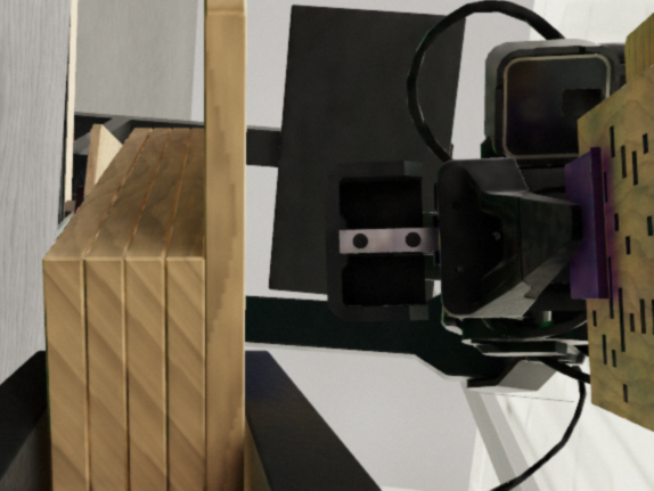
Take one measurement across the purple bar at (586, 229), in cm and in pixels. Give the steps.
Real size ≈ 4.4 cm
Edge pixels: (583, 153), (590, 298)
Size in pixels = √((590 - 583)² + (298 - 153)²) = 145 px
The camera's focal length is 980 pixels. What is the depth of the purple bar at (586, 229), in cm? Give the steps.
Distance = focal length · real size / size in pixels = 980 · 4.4 / 145 = 29.7 cm
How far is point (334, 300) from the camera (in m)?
0.379
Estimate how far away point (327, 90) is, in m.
2.068
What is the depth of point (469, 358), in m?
0.755
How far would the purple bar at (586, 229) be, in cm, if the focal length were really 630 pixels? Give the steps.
Distance = focal length · real size / size in pixels = 630 · 4.4 / 145 = 19.1 cm
